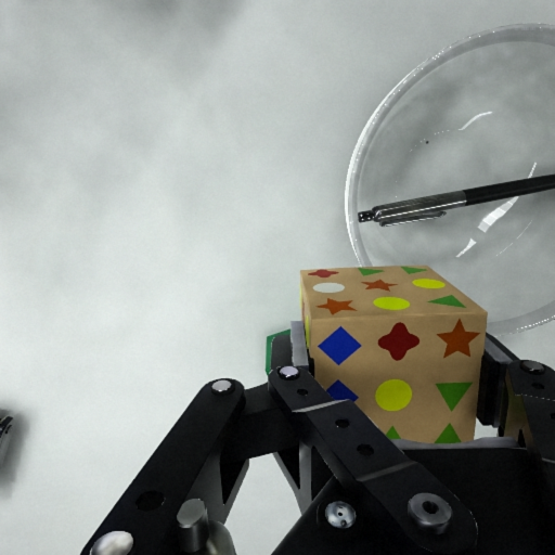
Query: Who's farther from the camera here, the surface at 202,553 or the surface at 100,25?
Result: The surface at 100,25.
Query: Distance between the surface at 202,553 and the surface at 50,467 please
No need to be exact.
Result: Approximately 14 inches.
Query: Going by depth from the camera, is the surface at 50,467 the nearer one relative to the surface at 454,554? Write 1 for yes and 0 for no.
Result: 0
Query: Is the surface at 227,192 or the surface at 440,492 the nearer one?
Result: The surface at 440,492.
